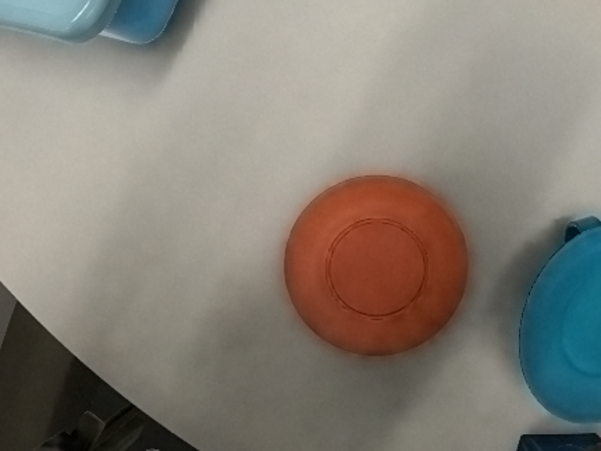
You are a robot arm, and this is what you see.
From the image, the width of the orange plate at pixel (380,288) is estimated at 96 mm.
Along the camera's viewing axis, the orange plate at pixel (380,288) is 220 mm out.
